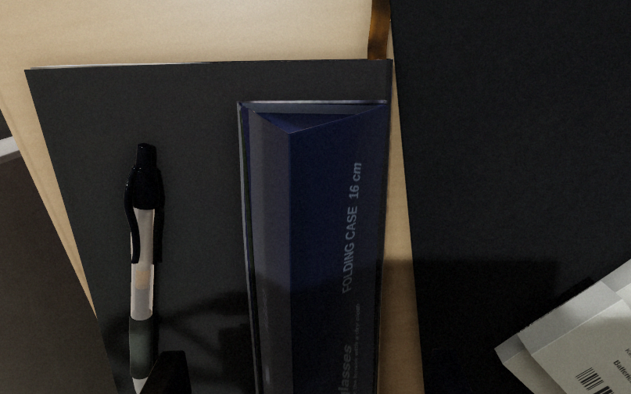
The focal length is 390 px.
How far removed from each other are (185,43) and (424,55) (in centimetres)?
10.3

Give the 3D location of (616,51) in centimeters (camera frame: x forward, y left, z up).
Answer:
(16.1, -12.8, 6.2)

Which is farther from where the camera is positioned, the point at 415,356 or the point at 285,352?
the point at 415,356

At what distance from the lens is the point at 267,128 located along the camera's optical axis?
12.4 cm

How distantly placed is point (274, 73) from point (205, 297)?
4.54 inches

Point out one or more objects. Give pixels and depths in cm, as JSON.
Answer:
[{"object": "pen", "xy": [147, 187], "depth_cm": 16.6}, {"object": "dark blue case", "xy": [321, 217], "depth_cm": 13.0}, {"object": "small white carton", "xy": [598, 321], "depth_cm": 17.8}]

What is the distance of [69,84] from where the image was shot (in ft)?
0.517

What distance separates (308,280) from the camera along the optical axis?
133 millimetres

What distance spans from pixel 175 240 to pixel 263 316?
56mm

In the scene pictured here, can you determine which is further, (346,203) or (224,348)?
(224,348)

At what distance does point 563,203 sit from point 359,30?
0.422ft

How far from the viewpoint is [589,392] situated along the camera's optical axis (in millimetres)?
194

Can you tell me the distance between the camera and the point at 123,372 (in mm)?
215

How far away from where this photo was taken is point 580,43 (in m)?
0.161

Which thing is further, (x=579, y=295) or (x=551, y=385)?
(x=551, y=385)

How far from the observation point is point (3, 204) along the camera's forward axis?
31.2 cm

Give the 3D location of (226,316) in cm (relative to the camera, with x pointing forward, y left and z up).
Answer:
(20.1, 4.6, -6.2)

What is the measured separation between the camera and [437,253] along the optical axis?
0.199m
